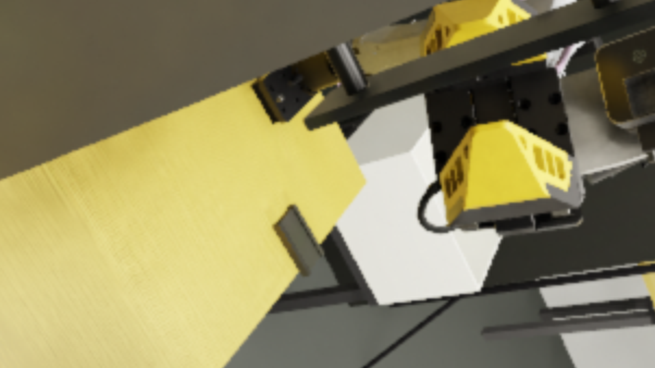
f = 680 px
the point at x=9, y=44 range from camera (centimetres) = 25.0
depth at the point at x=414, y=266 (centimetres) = 139.9
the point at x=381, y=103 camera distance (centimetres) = 24.2
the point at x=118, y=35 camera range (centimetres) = 22.5
